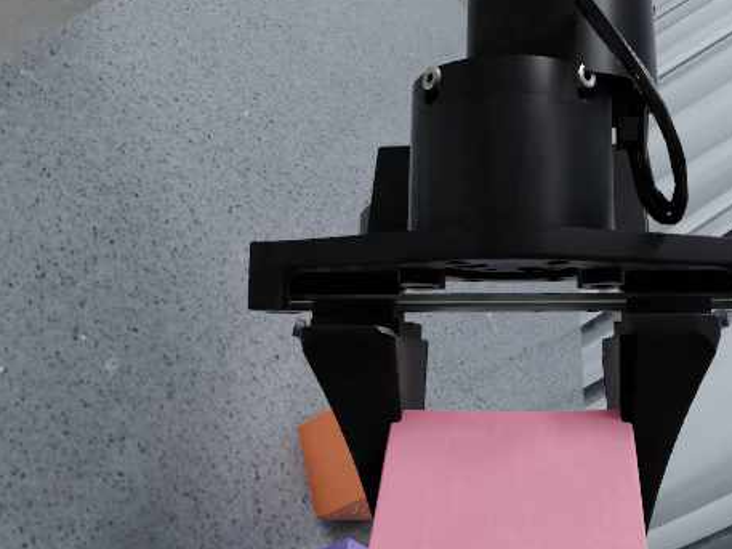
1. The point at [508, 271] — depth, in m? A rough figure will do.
Approximately 0.22 m.
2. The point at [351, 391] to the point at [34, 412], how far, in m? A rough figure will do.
Approximately 0.23 m.
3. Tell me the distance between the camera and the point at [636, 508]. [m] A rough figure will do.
Approximately 0.15 m.
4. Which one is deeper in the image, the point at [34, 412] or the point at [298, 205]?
The point at [298, 205].
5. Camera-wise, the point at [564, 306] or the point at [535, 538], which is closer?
The point at [535, 538].
